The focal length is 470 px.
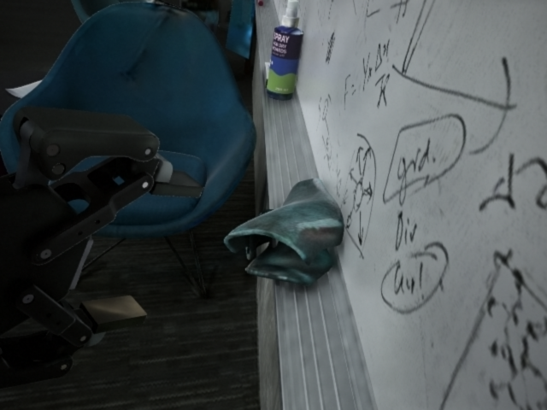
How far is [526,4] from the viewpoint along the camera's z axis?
0.213 m

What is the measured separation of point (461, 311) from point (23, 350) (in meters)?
0.243

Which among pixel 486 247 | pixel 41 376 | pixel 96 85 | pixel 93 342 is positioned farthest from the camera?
pixel 96 85

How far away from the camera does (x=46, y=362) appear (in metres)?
0.259

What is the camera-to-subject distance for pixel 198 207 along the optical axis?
1.360 metres

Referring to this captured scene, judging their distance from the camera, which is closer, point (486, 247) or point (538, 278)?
point (538, 278)

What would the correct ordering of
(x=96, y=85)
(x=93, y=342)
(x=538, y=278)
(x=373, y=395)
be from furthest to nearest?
(x=96, y=85) > (x=373, y=395) > (x=93, y=342) > (x=538, y=278)

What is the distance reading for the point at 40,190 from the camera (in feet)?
0.674

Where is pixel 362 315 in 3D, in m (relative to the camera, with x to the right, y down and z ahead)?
(0.077, 0.096, 0.409)

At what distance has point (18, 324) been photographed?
23.2 cm

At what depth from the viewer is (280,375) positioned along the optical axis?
1.298ft

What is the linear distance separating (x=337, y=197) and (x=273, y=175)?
16.8 centimetres

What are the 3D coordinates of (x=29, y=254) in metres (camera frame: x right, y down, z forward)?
(-0.108, 0.022, 0.210)

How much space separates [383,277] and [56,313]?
23.3cm

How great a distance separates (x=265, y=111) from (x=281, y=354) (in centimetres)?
56.0

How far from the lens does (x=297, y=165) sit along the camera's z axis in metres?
0.729

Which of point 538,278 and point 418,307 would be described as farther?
point 418,307

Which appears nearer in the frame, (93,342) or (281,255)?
(93,342)

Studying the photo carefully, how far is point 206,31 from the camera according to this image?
166.5 centimetres

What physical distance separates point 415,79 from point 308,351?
0.250 metres

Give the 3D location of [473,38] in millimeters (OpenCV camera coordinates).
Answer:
(109, -91, 259)

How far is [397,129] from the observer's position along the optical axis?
1.188ft

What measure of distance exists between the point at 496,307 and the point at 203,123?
155.3 centimetres
